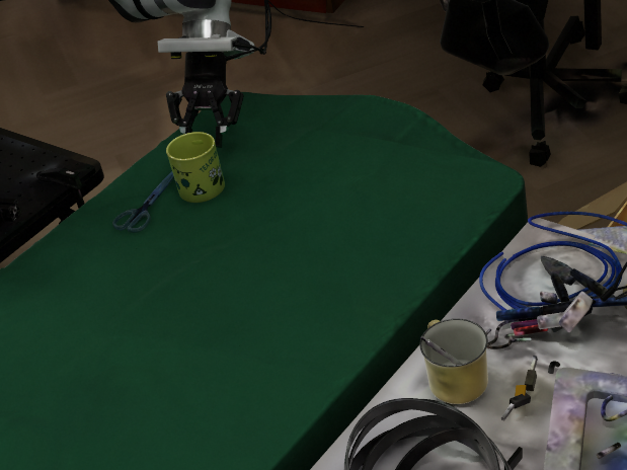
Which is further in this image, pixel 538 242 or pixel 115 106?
pixel 115 106

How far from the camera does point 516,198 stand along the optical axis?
2.07 metres

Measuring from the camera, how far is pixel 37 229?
2.26 metres

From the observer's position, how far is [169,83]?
3998 millimetres

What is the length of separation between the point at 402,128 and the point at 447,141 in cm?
9.2

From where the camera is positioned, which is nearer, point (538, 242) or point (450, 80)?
point (538, 242)

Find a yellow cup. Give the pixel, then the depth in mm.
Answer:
[193,171], 2153 mm

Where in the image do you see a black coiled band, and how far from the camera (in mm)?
[479,437], 1629 mm

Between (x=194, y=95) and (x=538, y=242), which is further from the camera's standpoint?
(x=194, y=95)

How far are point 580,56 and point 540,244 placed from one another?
1.90 m

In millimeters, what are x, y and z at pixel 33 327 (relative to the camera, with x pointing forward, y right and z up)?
(2006, -446, -148)

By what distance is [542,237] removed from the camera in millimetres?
2013

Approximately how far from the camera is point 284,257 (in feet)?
6.69

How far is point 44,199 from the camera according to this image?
89.84 inches

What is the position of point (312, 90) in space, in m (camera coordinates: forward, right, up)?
(3.831, -0.003, 0.448)

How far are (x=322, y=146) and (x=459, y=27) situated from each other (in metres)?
0.96

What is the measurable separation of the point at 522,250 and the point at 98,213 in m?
0.76

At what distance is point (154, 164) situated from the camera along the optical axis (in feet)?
7.59

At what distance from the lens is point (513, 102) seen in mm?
3606
